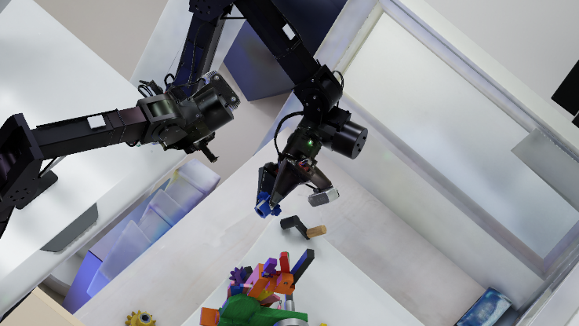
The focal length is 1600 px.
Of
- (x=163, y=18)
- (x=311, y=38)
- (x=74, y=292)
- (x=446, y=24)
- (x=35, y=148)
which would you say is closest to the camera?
(x=35, y=148)

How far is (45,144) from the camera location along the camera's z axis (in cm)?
236.6

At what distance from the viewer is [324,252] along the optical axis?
9.764 ft

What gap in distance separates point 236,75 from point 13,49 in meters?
1.246

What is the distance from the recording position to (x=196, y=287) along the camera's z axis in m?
2.897

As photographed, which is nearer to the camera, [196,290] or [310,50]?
[196,290]

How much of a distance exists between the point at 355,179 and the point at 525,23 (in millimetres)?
704

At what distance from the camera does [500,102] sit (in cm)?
286.5

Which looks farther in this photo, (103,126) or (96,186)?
(96,186)

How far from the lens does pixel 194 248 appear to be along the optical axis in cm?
294.6

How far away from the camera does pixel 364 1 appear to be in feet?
9.571

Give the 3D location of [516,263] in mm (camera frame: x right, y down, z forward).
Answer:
(433, 191, 3054)

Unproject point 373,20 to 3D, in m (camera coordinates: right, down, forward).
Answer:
(0.153, -0.262, 2.940)

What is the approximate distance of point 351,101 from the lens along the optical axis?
3.081m

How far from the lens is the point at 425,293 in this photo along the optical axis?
10.105 ft

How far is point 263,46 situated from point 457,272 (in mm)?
1170

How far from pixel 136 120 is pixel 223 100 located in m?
0.179
